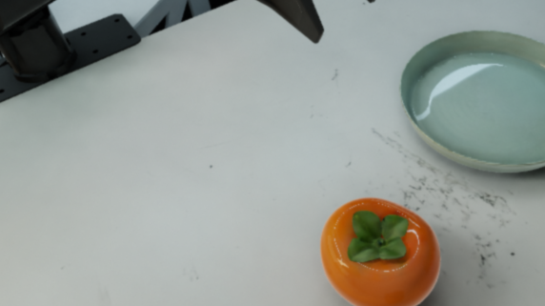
Prompt: Tell me how wide the orange persimmon at pixel 378,247 is.
Response: 86 mm

Prompt: Could you estimate how far the light green plate at pixel 508,84 is from the camera?
Response: 539 mm

Prompt: At what distance from the camera does the orange persimmon at pixel 378,247 appear?
Response: 370 mm

